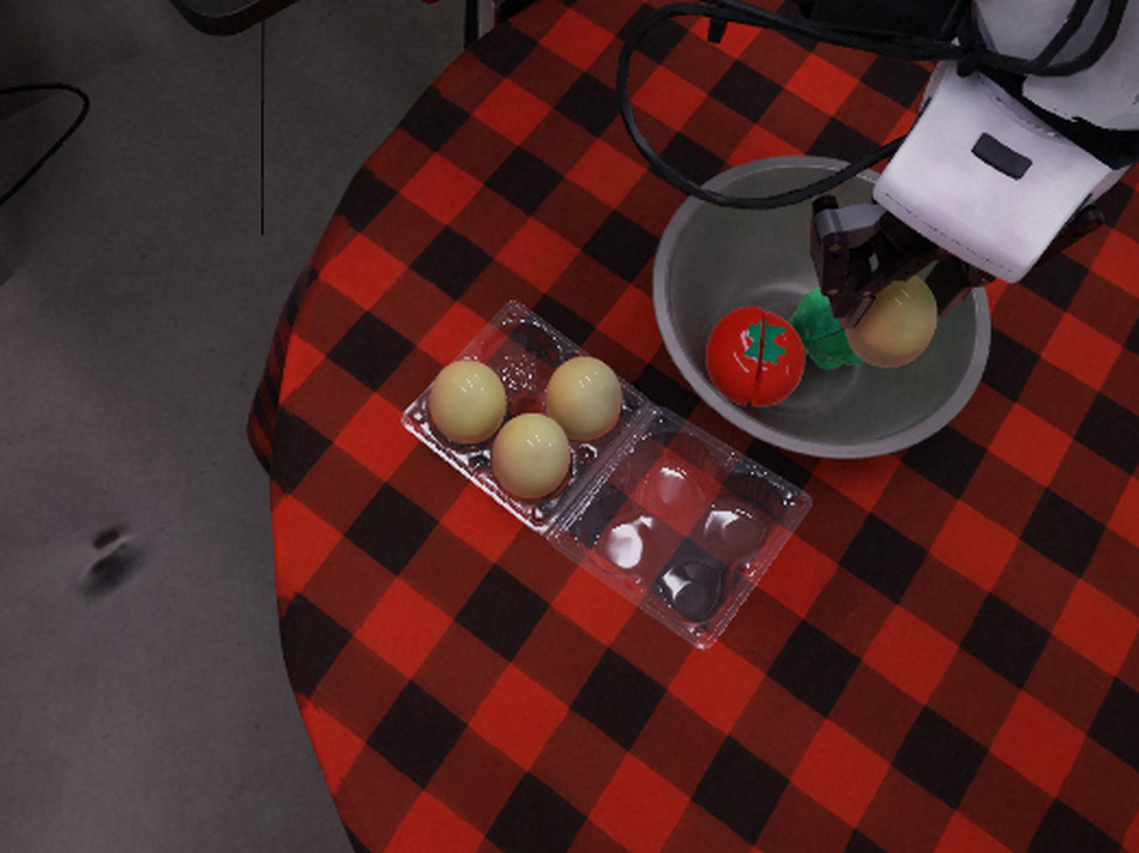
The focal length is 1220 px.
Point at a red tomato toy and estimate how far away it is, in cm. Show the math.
Location: (778, 368)
Endpoints: (774, 404), (786, 321)
Size in pixels = sqrt((786 - 774)^2 + (404 - 321)^2) = 84 px
True size: about 5.1 cm
Depth = focal length * true size / size in pixels = 1220 * 5.1 / 84 = 74.1 cm
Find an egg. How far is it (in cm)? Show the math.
Location: (573, 386)
Endpoints: (555, 370), (611, 426)
Size in pixels = sqrt((611 - 555)^2 + (426 - 370)^2) = 79 px
True size: about 4.6 cm
Depth = focal length * true size / size in pixels = 1220 * 4.6 / 79 = 71.0 cm
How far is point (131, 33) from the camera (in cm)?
178.3
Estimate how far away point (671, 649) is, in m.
0.69
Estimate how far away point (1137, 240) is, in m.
0.83
